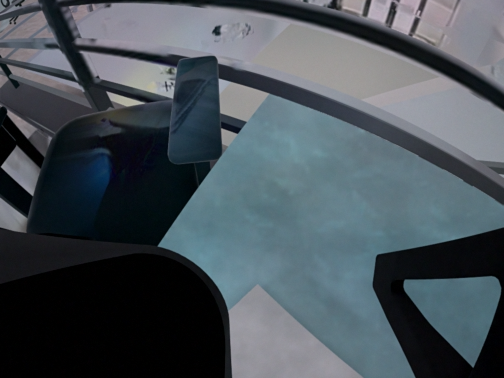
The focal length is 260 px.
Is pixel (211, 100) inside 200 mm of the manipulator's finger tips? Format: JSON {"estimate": false}
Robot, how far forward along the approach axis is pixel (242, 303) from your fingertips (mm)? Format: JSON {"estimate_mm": 45}
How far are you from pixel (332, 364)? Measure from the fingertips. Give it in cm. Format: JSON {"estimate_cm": 8.7}
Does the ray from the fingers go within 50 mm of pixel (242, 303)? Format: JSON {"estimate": true}
